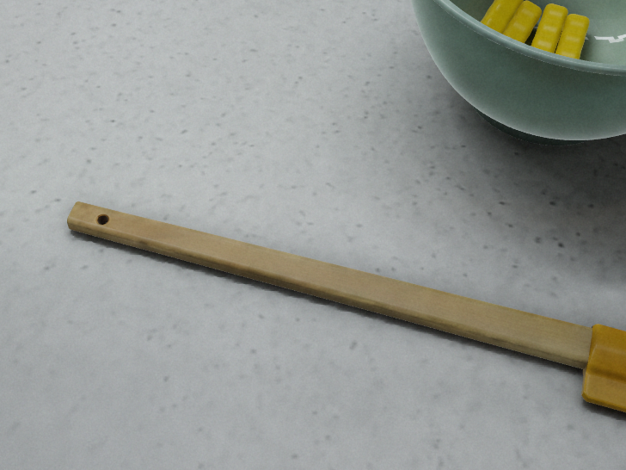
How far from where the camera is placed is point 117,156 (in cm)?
44.4

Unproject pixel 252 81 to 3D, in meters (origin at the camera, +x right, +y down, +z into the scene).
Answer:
(-0.030, -0.075, 0.478)

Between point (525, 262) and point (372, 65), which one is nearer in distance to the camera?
point (525, 262)

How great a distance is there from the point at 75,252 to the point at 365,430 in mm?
144

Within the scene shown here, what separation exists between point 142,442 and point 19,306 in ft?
0.26

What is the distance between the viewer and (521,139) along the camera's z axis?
463 mm

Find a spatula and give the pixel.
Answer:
(624, 361)

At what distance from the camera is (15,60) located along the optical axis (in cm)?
47.7

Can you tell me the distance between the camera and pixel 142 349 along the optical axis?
38.3 centimetres

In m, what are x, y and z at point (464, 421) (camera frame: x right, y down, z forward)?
(0.058, 0.071, 0.372)

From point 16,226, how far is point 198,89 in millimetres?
113

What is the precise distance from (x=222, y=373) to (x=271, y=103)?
0.487 feet

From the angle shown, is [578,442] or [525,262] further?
[525,262]

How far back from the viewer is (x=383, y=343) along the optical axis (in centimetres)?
39.1

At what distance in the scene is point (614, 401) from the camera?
37.5cm

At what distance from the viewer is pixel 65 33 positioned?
0.49 metres

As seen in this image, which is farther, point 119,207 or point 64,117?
point 64,117

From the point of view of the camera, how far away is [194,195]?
432 millimetres
